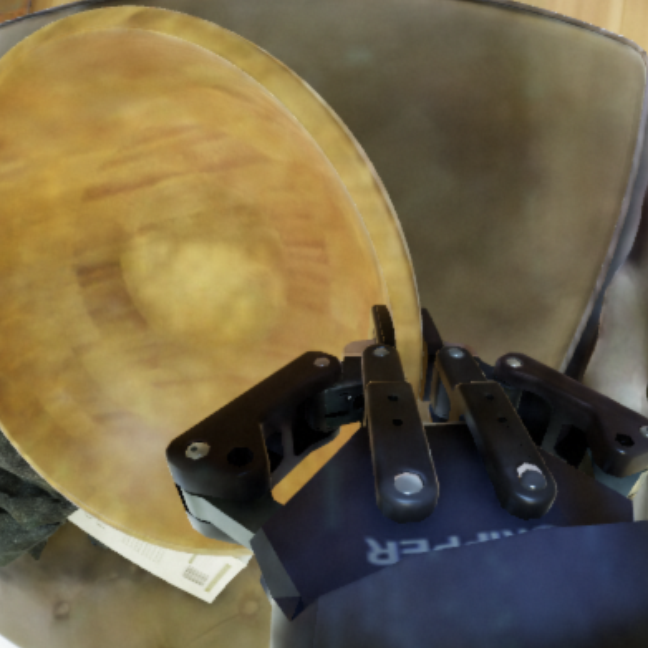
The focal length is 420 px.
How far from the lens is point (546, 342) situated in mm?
309

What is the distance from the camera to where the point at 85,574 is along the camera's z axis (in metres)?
0.427

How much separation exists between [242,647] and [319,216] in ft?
1.598

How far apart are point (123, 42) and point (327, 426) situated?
16.2cm

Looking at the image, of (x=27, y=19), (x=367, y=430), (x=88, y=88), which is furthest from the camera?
(x=27, y=19)

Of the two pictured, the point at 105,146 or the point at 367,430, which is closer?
the point at 367,430

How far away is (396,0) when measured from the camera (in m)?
0.229

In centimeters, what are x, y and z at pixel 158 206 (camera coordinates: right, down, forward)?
(-10.7, -7.5, 25.0)

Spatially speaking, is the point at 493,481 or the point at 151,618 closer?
the point at 493,481

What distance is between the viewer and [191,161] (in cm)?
22.7

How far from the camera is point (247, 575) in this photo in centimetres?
45.6

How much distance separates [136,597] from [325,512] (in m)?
0.514

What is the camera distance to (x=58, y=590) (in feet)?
1.335

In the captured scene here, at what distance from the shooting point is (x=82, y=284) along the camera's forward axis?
0.870 ft

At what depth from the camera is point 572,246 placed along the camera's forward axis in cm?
26.7

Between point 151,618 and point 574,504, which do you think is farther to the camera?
point 151,618

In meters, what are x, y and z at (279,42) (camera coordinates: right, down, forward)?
(-0.035, -0.201, 0.254)

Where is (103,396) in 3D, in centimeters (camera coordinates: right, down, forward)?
(-16.1, 5.3, 27.5)

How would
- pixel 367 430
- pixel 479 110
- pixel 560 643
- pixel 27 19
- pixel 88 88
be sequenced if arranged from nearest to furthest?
pixel 560 643
pixel 367 430
pixel 88 88
pixel 479 110
pixel 27 19

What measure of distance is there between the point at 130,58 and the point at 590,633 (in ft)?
0.720

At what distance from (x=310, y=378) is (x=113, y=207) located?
0.693 ft

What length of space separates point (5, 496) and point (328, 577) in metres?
0.424

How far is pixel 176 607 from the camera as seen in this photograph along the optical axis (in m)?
0.416
